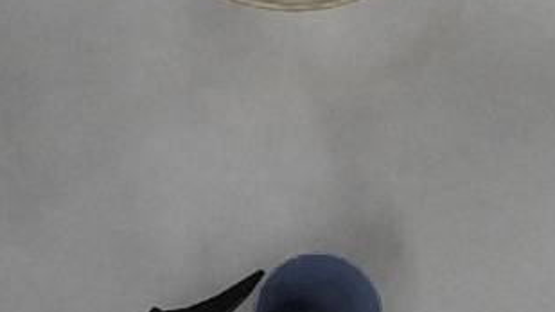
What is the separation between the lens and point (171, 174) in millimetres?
901

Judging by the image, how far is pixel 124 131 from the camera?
90.6cm

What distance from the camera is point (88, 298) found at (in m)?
0.870

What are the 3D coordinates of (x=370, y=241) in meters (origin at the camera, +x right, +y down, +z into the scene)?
(0.065, 0.059, 0.902)

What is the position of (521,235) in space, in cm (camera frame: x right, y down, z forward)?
(17.4, 5.8, 91.5)

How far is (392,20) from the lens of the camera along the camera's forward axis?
3.128 feet

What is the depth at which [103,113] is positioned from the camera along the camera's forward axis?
2.980 feet

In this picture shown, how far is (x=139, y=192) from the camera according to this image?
0.895m

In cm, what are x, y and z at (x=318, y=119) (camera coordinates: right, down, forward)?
(2.9, -2.6, 92.4)

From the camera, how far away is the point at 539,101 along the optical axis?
94.7cm

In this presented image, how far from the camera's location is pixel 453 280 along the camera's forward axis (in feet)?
2.952

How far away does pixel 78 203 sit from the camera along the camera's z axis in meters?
0.888
